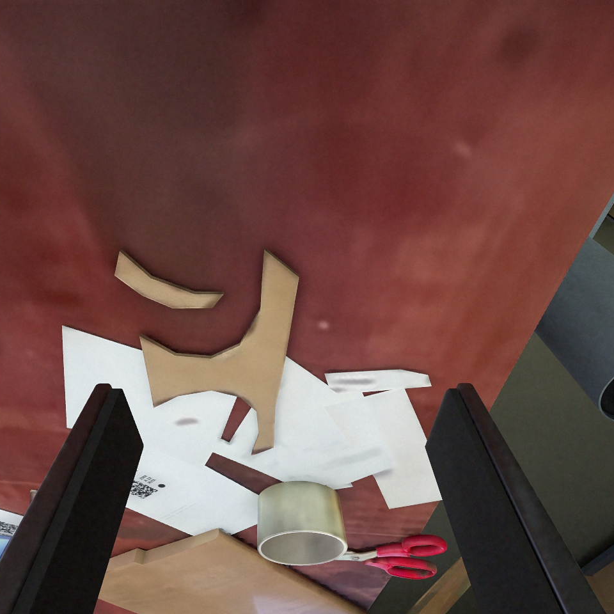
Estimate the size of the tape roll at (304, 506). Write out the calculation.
True size: about 8.6 cm
Opposite edges: (257, 523), (343, 523)
Size in the image = 343 - 257 = 86 px
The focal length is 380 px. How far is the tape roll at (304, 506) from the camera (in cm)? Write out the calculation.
Depth = focal length * true size / size in the image = 380 * 8.6 / 86 = 38.0 cm
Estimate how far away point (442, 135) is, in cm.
19.6
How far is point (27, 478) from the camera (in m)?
0.405
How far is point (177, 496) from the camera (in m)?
0.417
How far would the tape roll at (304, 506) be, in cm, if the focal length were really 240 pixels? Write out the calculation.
Depth = focal length * true size / size in the image = 240 * 8.6 / 86 = 24.0 cm
